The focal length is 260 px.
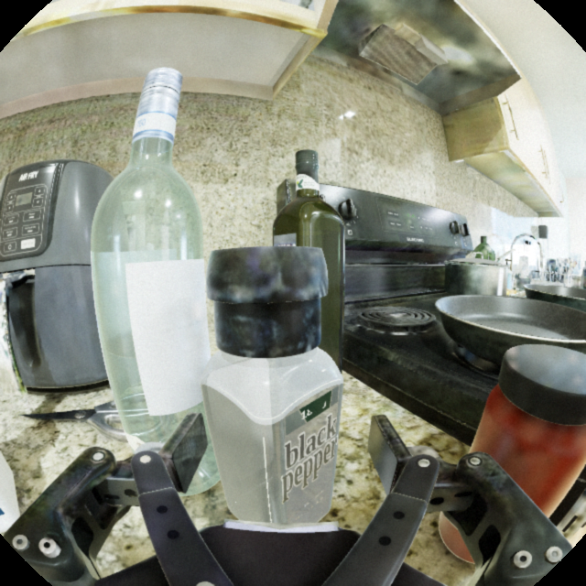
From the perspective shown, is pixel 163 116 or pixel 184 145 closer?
pixel 163 116

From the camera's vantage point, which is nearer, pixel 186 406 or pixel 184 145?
pixel 186 406

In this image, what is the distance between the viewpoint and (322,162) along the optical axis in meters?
0.634

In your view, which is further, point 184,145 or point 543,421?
point 184,145

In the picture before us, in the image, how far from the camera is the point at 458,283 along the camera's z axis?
0.635m

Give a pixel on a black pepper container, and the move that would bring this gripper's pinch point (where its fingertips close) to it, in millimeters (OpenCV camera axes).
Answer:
[292,444], offset (3, -4, -28)

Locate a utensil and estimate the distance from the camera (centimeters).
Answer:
(107, 415), 20.6 centimeters

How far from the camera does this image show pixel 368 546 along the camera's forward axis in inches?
1.39

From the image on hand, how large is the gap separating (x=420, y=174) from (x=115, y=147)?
36.84 inches

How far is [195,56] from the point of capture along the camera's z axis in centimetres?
38.0

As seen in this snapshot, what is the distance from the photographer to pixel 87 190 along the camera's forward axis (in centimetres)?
24.3

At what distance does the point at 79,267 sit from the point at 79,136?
424 mm

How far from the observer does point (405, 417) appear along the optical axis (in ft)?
0.786

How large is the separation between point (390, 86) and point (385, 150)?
12.27 inches

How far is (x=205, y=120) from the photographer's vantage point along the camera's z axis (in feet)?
1.630

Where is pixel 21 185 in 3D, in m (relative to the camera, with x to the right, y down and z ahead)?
(-0.338, -0.134, 0.177)

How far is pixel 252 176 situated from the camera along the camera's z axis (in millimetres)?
565

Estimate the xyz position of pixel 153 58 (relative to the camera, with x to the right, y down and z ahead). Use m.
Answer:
(-0.308, -0.519, 0.349)

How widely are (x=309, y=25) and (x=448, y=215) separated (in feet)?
2.395
